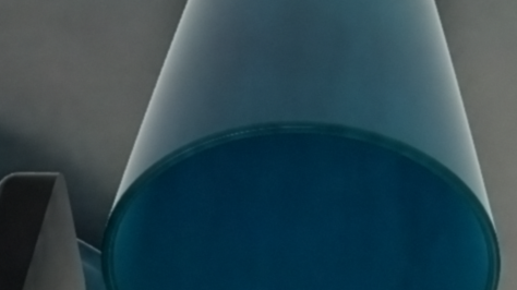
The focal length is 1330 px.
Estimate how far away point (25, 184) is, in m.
0.132
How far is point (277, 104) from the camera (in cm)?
12.8
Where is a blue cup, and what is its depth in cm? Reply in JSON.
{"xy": [245, 169], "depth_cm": 17.1}
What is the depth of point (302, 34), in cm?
13.9
